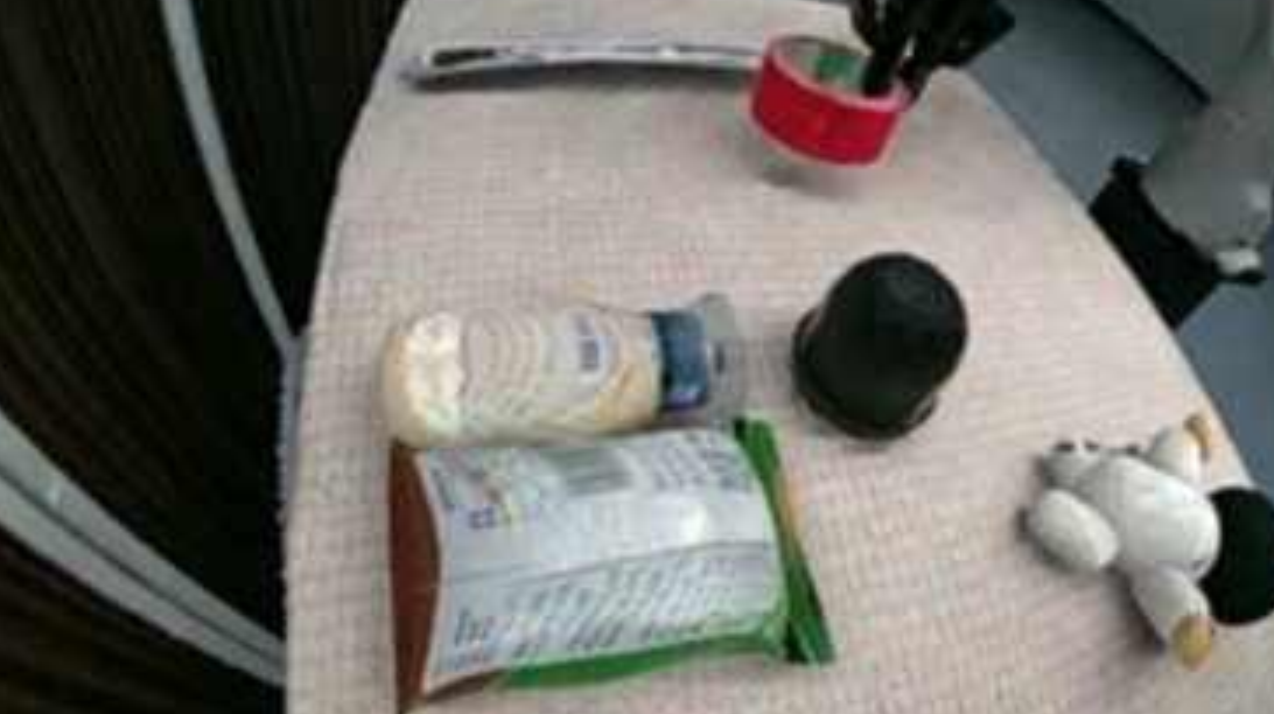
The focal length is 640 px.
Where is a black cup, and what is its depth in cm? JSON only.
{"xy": [901, 365], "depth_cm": 26.4}
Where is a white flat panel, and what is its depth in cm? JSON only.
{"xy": [432, 57], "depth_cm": 37.5}
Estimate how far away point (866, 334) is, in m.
0.265
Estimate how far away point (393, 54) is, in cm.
42.5
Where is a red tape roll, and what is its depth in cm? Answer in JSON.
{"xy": [806, 96], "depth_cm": 35.2}
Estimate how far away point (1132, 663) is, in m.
0.267
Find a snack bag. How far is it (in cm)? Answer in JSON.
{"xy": [565, 551], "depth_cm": 18.3}
